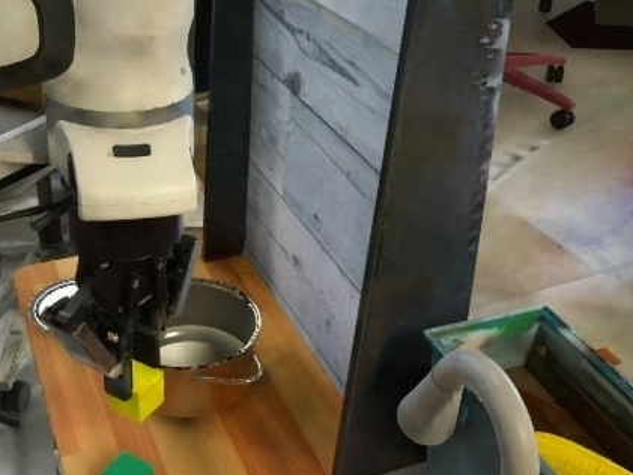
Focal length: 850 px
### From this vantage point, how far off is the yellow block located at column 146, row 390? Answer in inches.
23.5 in.

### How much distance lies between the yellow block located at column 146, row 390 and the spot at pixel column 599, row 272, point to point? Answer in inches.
63.9 in.

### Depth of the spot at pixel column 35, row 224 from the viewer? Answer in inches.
18.4 in.

